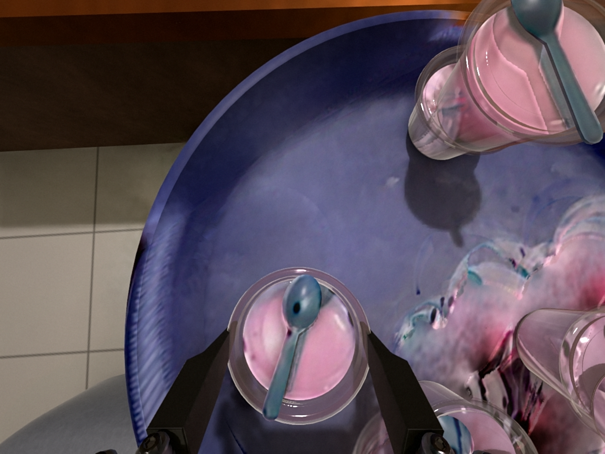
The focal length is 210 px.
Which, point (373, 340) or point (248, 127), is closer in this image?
point (373, 340)

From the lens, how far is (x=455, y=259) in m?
0.174

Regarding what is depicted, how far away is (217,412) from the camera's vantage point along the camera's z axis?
0.502 feet

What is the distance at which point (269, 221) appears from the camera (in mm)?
168

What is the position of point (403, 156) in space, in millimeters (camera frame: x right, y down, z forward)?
(86, -60, 179)

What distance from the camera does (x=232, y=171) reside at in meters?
0.162

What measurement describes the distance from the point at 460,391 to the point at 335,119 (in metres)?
0.240

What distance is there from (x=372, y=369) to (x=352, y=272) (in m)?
0.072

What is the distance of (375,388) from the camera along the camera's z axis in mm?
100

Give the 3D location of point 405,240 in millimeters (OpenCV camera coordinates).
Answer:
(85, 11, 173)

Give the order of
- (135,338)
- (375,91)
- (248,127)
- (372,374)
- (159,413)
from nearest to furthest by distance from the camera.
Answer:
(159,413), (372,374), (135,338), (248,127), (375,91)

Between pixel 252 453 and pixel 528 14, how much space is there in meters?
0.295

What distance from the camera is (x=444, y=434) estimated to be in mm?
110

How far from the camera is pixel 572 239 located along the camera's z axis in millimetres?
179

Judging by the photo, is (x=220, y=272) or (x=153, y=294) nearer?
(x=153, y=294)

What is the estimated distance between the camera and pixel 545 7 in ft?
0.285

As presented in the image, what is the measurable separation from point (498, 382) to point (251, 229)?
229mm
